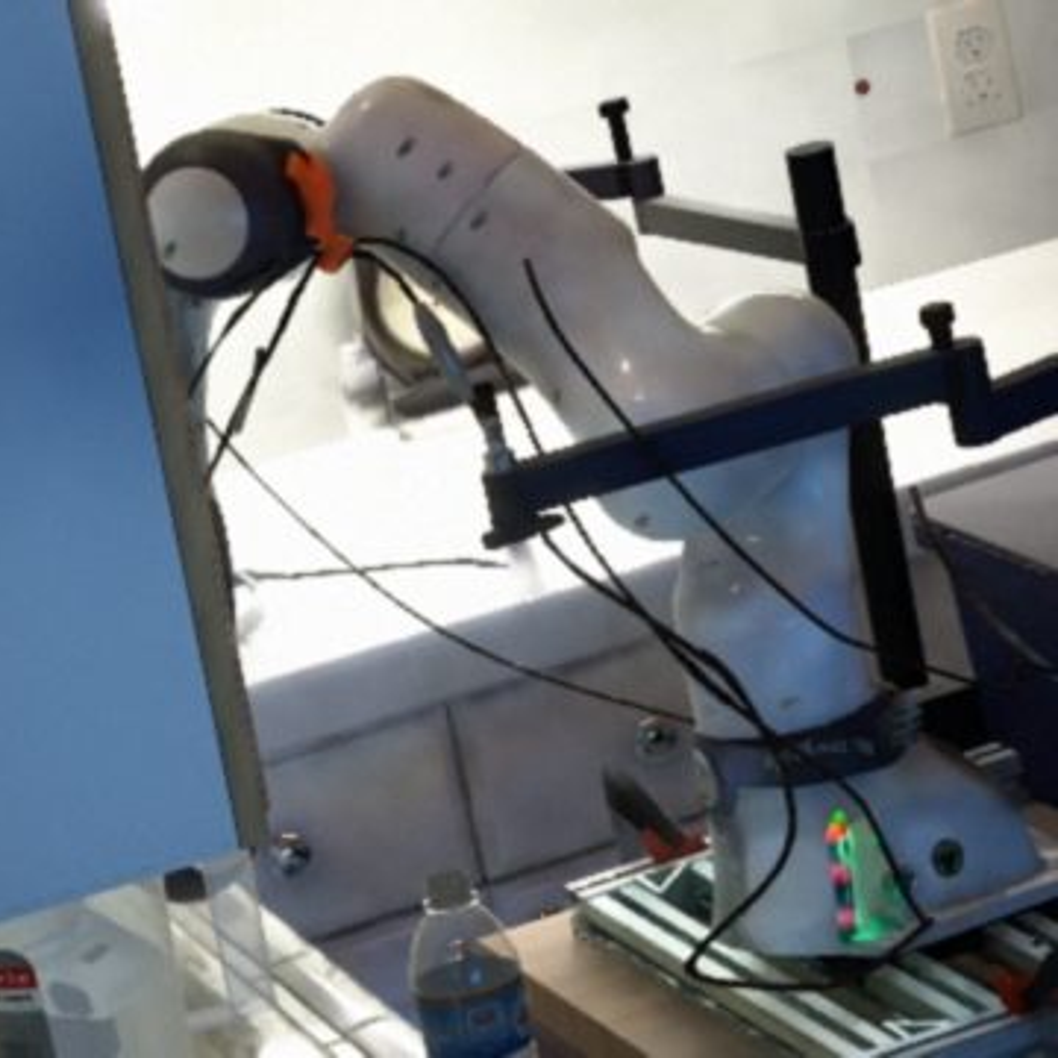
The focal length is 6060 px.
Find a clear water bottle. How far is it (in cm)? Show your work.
Position in the image: (471, 1024)
Opposite edges: (409, 979), (517, 958)
Size in pixels = √((517 - 409)² + (979 - 958)²) = 110 px
Actual size ≈ 6.2 cm
Depth = focal length · actual size / size in pixels = 6060 · 6.2 / 110 = 341.6 cm
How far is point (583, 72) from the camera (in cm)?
514.9
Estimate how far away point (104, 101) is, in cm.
253.4
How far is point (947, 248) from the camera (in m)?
5.280
